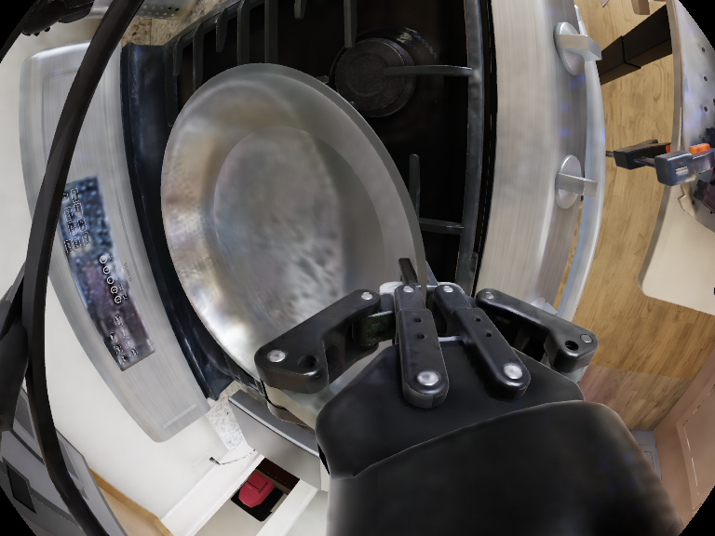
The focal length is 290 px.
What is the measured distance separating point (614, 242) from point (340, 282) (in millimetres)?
1258

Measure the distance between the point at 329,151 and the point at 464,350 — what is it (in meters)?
0.145

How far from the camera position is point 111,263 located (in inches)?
12.99

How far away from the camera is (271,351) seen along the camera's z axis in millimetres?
85

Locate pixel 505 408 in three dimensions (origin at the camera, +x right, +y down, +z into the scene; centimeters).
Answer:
(4.0, 3.8, 6.5)

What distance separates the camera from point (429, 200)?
0.987 feet

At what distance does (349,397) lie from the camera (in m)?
0.072

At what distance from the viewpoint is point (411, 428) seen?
0.062 metres

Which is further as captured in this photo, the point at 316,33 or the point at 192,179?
the point at 316,33

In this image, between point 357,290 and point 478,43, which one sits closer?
point 357,290

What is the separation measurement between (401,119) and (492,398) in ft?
0.893

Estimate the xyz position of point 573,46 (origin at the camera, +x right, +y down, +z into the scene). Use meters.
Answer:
(0.171, -0.175, 0.132)

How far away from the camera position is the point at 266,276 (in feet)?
0.836

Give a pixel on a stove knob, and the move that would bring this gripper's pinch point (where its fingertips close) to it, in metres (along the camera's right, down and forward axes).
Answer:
[566, 195], offset (0.150, -0.065, 0.030)

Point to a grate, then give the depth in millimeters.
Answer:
(465, 254), 254 millimeters

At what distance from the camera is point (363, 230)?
186 mm

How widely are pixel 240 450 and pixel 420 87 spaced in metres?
1.183

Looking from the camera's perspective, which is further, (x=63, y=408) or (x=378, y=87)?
(x=63, y=408)

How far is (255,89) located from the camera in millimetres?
162
